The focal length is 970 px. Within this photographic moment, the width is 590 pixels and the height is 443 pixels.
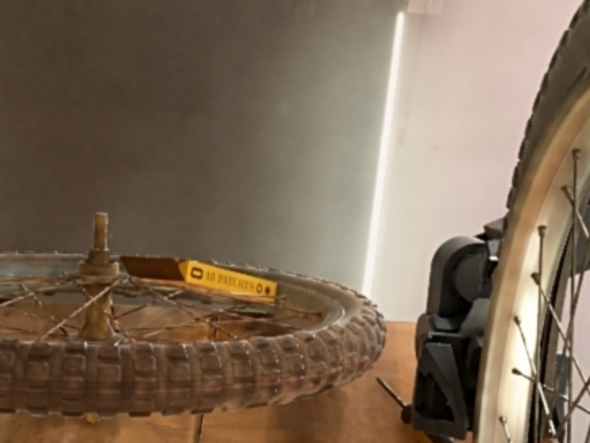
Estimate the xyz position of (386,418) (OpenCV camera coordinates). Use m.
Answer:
(0.083, 0.179, 0.881)

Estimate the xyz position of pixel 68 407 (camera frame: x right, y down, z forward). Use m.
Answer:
(-0.139, 0.114, 0.592)

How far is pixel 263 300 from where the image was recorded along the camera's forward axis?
3.127ft

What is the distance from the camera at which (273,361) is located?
0.64 meters

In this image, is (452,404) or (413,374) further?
(413,374)

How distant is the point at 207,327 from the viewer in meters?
0.99

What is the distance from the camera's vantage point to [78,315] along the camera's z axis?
99.3 cm

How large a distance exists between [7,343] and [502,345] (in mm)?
315

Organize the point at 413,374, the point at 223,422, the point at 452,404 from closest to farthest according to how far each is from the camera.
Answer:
the point at 452,404 < the point at 223,422 < the point at 413,374

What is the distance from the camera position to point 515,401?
2.095ft

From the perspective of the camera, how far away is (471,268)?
776 mm

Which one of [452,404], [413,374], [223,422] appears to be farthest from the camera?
[413,374]

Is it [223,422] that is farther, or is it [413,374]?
[413,374]

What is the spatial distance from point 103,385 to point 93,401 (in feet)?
0.04

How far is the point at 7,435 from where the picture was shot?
32.28 inches

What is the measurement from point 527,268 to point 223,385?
0.20m

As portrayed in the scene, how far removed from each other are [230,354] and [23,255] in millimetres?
465

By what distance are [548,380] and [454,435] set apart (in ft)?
0.24

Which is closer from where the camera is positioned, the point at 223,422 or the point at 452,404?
the point at 452,404

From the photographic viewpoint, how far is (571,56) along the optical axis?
0.50 m

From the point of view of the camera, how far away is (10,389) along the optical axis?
23.10 inches

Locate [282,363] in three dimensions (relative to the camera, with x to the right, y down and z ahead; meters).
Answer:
(-0.008, 0.095, 0.648)

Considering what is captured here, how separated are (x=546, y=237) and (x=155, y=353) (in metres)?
0.25
